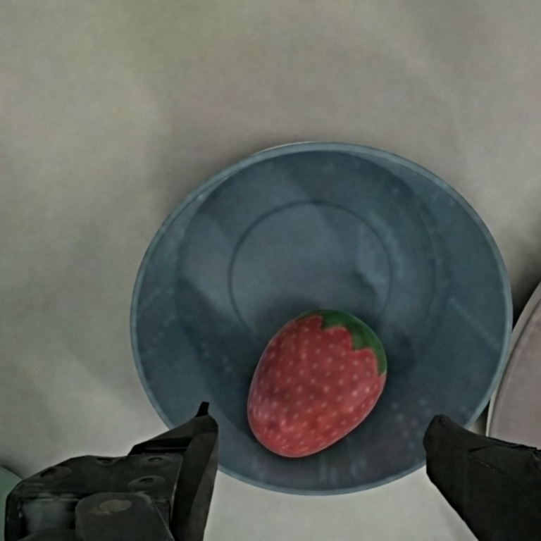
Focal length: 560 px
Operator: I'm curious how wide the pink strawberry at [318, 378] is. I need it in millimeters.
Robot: 54 mm
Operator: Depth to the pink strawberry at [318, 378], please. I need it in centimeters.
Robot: 18.0 cm
